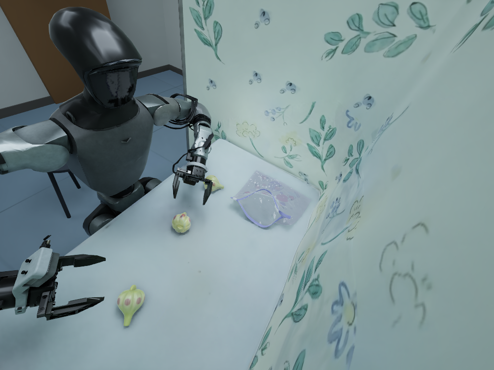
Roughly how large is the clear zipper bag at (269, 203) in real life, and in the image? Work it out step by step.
Physical size ~ 25.2 cm
Opposite edges: (243, 187), (297, 220)
Size in pixels = sqrt((297 - 243)**2 + (220 - 187)**2) = 63 px
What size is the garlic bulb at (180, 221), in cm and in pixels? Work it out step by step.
Physical size ~ 6.1 cm
Opposite edges: (176, 215), (186, 230)
Size in pixels = sqrt((186 - 176)**2 + (230 - 215)**2) = 18 px
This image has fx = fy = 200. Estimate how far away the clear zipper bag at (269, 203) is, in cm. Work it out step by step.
Depth = focal length * physical size / size in pixels = 200 * 25.2 / 63 = 80.0 cm
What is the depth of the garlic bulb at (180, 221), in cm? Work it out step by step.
Depth = focal length * physical size / size in pixels = 200 * 6.1 / 18 = 67.8 cm
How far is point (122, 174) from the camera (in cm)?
57.9
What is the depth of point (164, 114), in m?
0.586
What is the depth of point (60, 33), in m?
0.318
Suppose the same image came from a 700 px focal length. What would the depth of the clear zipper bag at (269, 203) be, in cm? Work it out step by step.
Depth = focal length * physical size / size in pixels = 700 * 25.2 / 63 = 280.0 cm
